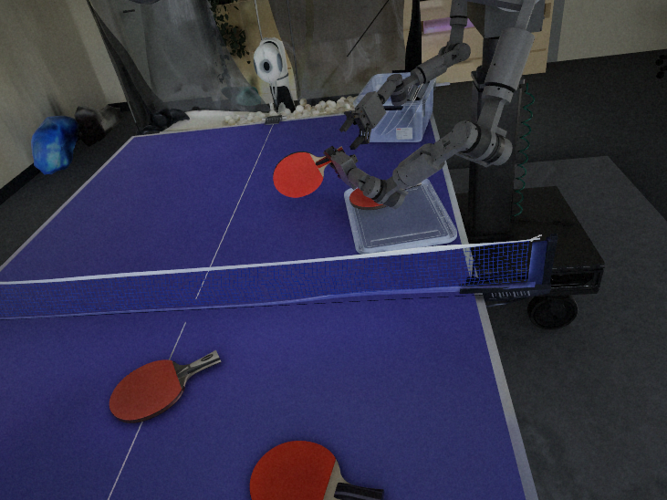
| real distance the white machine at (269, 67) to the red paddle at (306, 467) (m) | 1.9 |
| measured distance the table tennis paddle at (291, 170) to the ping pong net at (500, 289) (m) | 0.8 |
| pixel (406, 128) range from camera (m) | 1.9 |
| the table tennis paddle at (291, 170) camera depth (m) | 1.6 |
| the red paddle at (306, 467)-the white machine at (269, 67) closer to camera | red paddle |
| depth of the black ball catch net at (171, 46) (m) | 2.5 |
